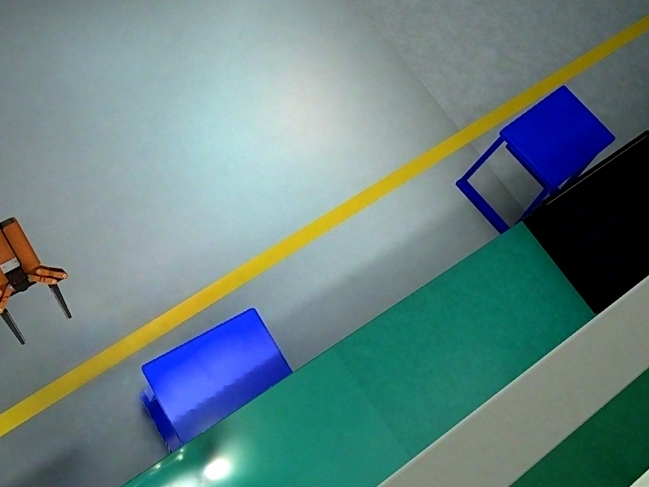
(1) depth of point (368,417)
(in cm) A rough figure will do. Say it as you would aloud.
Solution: One hundred eighty-three centimetres
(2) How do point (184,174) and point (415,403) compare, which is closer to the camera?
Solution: Point (415,403)
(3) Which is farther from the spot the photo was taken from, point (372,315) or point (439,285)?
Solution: Point (372,315)
